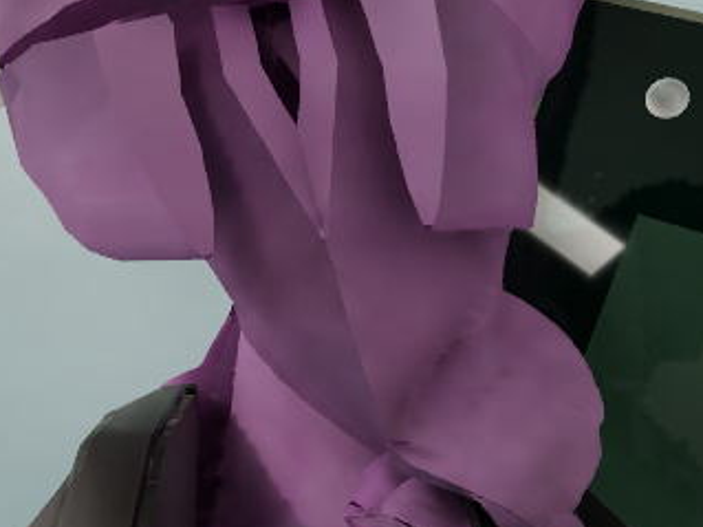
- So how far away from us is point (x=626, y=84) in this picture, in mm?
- 141 mm
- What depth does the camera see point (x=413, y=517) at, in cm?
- 6.8 cm
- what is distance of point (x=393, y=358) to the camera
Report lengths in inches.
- 2.6 in
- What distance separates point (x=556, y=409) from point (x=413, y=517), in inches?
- 0.6 in
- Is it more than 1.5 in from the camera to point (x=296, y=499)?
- yes
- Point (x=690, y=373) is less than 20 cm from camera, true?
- yes
